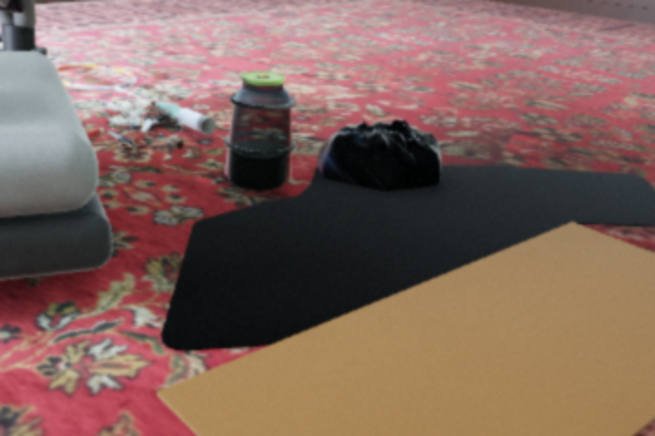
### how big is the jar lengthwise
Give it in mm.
About 164 mm.

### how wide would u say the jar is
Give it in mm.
About 104 mm.

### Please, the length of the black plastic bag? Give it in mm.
About 205 mm.

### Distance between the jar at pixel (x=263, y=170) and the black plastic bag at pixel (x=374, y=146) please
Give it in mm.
About 196 mm.

